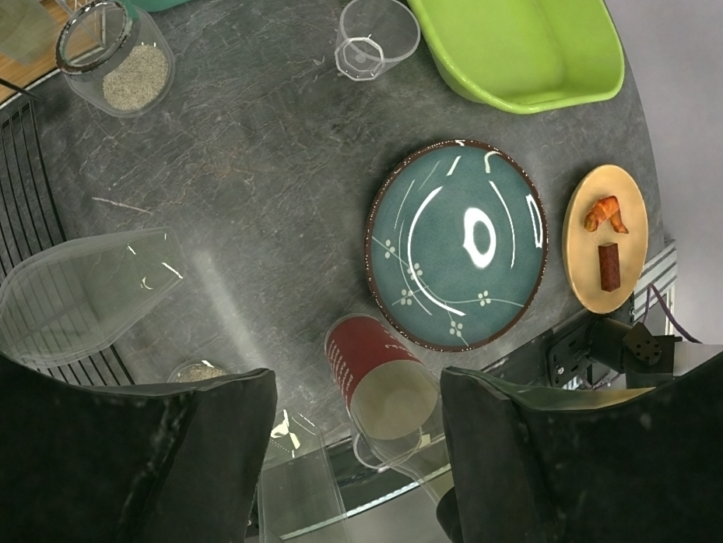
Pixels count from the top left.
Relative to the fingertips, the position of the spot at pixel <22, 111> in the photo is higher.
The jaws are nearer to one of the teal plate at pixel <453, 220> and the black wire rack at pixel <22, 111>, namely the teal plate.
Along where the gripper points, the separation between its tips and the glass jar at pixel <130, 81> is 0.158 m.
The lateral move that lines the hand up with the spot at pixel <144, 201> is 0.195 m to the left.
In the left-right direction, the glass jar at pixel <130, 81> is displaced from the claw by 0.166 m to the left.
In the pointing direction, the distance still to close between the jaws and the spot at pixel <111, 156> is 0.193 m.
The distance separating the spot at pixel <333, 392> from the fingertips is 0.259 m.
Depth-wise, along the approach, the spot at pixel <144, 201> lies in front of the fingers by 0.185 m.
